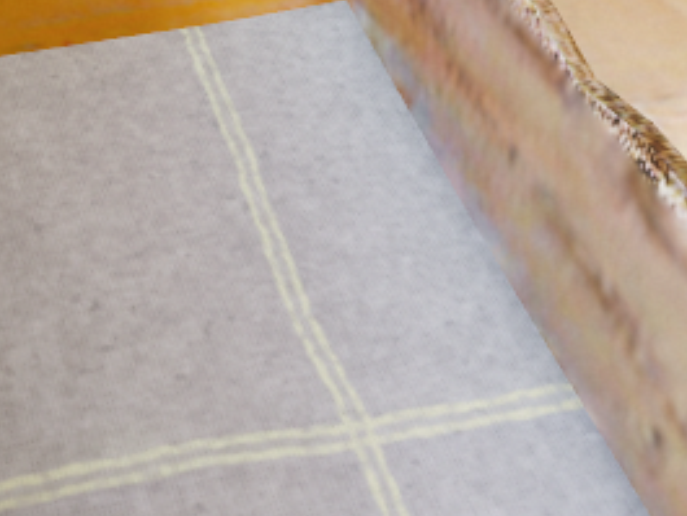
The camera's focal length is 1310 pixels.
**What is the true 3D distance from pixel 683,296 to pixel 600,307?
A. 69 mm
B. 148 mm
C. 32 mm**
C.

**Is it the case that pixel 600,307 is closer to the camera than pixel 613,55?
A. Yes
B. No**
A.

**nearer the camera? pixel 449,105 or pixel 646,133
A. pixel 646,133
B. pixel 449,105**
A.

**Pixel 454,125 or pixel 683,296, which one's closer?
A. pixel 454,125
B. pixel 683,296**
B.

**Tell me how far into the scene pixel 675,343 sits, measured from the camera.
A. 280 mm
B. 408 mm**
A.

